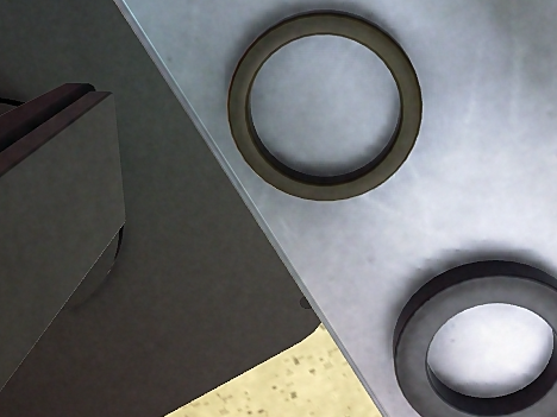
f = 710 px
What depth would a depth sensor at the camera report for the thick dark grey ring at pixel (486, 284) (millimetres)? Approximately 139 mm.
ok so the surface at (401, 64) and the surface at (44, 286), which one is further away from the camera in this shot The surface at (401, 64), I'd say.
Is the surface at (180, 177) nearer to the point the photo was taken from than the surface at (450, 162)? Nope.
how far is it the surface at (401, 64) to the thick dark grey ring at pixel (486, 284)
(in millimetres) They're about 47 mm apart.
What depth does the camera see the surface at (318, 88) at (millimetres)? About 133 mm.
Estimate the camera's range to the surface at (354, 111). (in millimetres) Depth: 134 mm.
